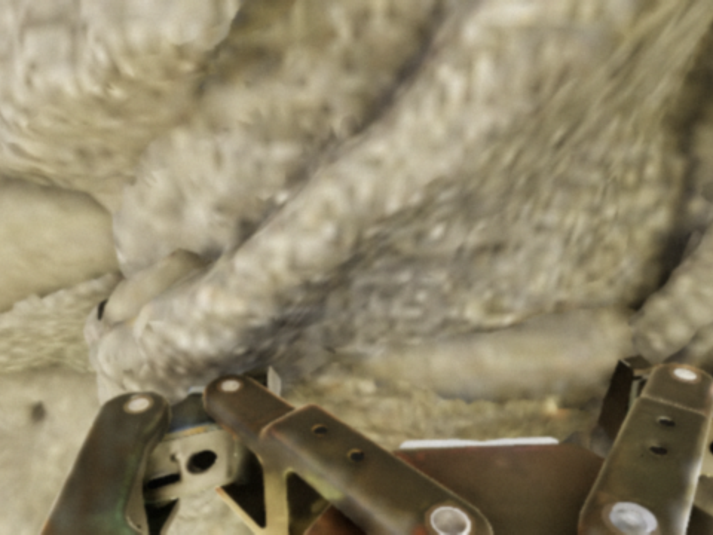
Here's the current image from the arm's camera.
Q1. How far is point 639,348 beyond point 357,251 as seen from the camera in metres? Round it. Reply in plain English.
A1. The distance from the camera to point 639,348 exceeds that to point 357,251 by 0.04 m.

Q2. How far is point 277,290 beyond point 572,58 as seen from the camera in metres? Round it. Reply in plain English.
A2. The distance from the camera to point 277,290 exceeds that to point 572,58 by 0.02 m.

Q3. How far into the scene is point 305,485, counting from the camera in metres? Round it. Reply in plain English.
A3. The photo places point 305,485 at a depth of 0.09 m.

